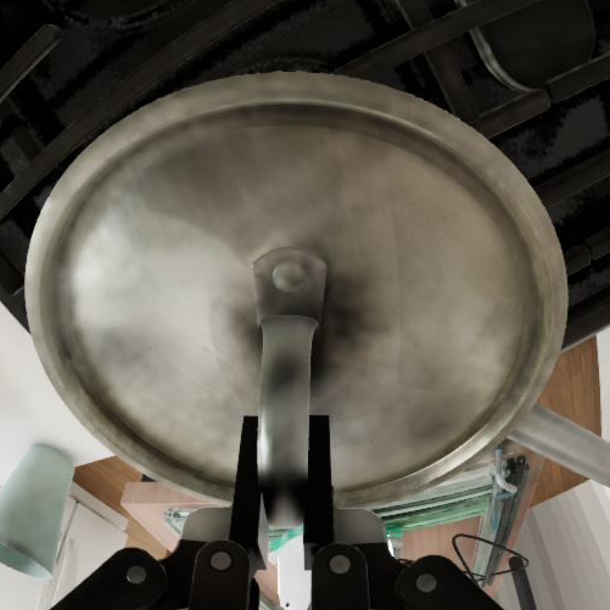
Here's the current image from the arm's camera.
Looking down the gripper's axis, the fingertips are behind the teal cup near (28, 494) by 0.07 m.
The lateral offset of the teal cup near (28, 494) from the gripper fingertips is 0.25 m to the left.
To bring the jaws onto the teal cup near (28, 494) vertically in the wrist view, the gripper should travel 0.23 m down.
